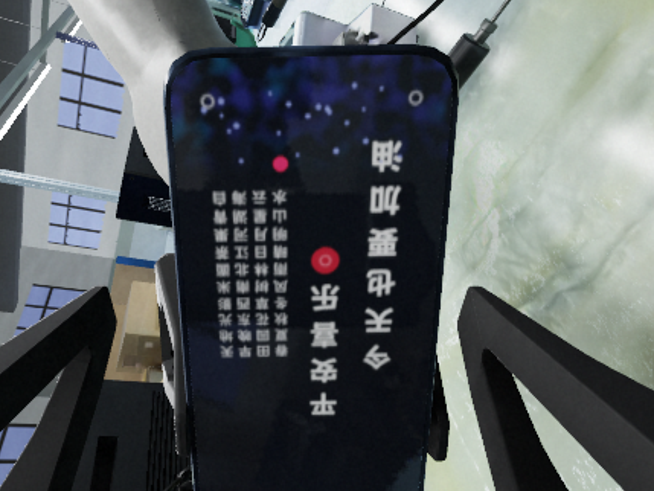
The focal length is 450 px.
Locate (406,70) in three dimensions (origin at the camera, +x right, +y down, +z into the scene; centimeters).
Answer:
(1.9, -4.3, 11.1)

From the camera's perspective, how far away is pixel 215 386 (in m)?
0.135

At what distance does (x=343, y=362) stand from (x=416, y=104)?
0.247 ft

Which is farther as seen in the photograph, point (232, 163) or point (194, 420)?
point (194, 420)

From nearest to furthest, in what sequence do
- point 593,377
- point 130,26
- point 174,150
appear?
point 593,377 < point 174,150 < point 130,26

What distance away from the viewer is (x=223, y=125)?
0.110 metres

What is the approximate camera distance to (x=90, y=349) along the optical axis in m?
0.102

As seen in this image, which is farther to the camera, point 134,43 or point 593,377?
point 134,43

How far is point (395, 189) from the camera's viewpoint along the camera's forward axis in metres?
0.121

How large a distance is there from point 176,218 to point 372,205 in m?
0.053

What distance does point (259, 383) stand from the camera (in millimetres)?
136

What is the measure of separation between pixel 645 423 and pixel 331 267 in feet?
0.242

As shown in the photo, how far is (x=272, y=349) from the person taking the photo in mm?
133

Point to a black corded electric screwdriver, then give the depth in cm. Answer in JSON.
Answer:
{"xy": [465, 52], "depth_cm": 44.3}

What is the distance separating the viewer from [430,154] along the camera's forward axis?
119 mm

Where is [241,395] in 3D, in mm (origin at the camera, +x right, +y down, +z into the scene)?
(-26, 45, 137)

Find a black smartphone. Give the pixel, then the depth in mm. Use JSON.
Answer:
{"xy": [336, 452], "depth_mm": 148}

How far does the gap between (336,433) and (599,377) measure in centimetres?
8.7

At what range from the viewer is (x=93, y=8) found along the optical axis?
1.059 feet
